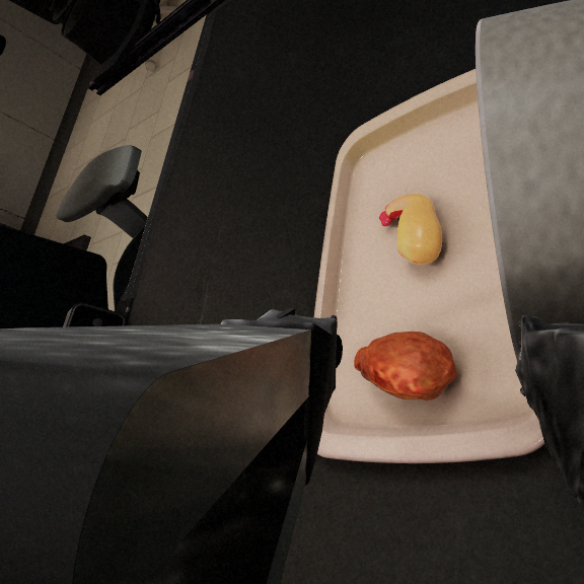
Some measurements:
lens-to-reddish oval toy at pixel (406, 357) distance:
25.5 cm
fingertip proximity point (307, 59) or point (543, 131):
Point (543, 131)
gripper lateral delta to point (230, 266):
Left by 12.3 cm
wrist frame vert delta from the gripper axis to the reddish oval toy at pixel (406, 357):
Down by 7.2 cm
end effector to point (230, 266) axial:
33.3 cm
